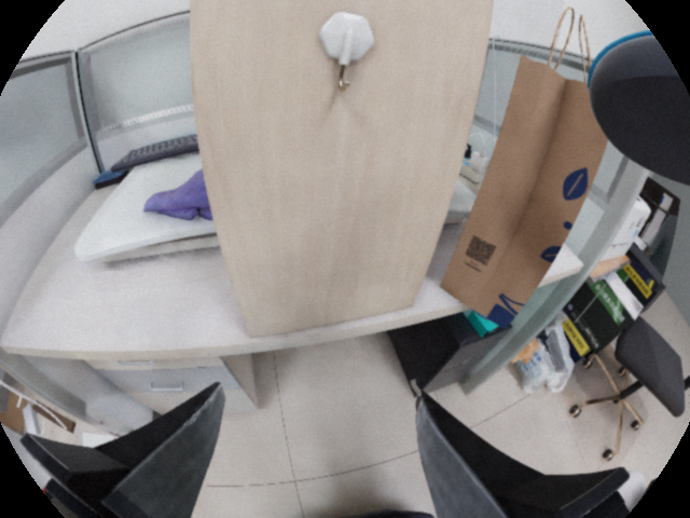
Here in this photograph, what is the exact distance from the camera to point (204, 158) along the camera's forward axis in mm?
140

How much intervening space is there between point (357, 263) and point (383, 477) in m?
0.879

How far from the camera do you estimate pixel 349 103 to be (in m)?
0.145

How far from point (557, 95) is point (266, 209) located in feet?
0.918

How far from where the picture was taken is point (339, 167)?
174 millimetres

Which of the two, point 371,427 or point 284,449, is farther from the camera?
point 371,427

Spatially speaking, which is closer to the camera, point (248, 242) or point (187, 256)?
point (248, 242)

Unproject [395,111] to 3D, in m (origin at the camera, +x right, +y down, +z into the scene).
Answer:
(0.034, -0.099, 0.156)

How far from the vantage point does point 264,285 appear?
0.225 metres

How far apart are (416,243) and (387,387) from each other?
0.885 metres

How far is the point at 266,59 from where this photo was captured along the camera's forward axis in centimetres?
11.3

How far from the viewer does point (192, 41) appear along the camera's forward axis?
9.1 cm

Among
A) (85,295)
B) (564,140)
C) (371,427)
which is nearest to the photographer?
(564,140)

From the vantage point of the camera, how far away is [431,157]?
0.614 ft

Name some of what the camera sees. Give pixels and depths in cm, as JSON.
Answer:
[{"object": "brown paper bag", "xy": [535, 210], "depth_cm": 21.8}, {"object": "black keyboard", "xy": [177, 148], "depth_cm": 48.6}, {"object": "office chair", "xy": [626, 354], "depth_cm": 60.8}]

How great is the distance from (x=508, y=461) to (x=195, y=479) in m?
0.101

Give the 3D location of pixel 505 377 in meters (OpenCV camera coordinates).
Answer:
(0.743, 0.548, 0.977)

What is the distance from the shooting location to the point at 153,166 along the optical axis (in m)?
0.468
